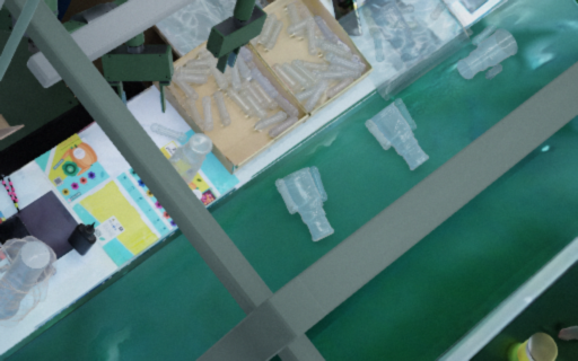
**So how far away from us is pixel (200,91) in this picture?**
~3.83 meters

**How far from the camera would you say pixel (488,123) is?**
~4.18 meters

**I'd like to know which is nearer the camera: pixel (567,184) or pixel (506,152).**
pixel (506,152)

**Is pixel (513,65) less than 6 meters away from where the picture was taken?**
yep

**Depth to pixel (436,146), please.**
~4.08 meters

